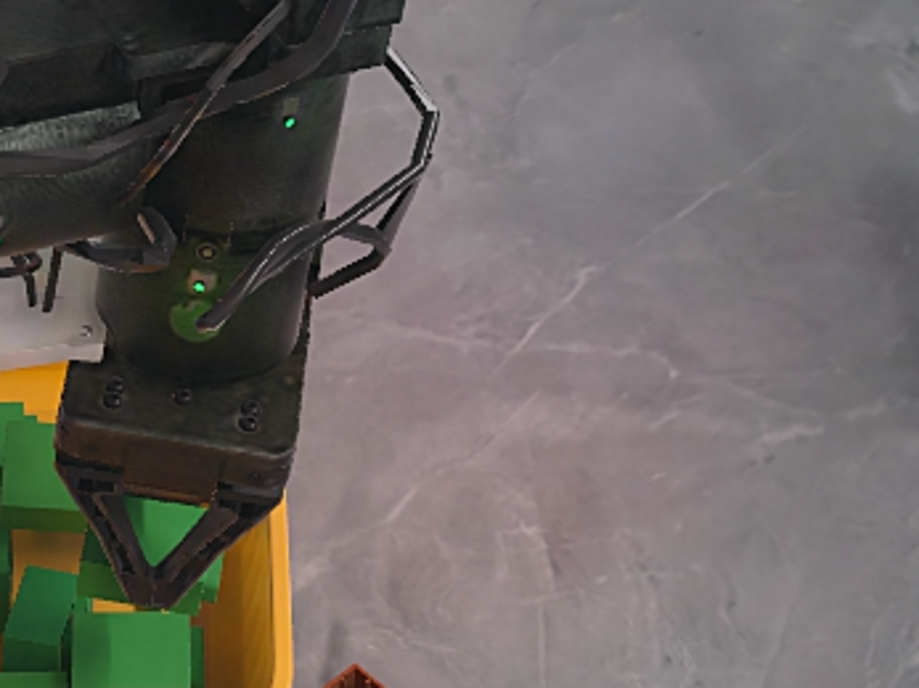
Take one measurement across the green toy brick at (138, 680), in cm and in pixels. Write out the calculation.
True size ≈ 4.3 cm
Edges: (72, 680), (203, 680)
Size in the image = 203 − 72 = 131 px
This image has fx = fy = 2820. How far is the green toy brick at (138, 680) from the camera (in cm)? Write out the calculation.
Distance from the camera = focal length × true size / size in the image = 2820 × 4.3 / 131 = 92.6 cm
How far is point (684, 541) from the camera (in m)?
0.998
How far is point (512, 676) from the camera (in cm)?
95.4
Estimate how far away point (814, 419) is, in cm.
104.0
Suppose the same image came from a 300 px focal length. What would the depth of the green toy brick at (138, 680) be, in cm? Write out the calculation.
Distance from the camera = focal length × true size / size in the image = 300 × 4.3 / 131 = 9.8 cm
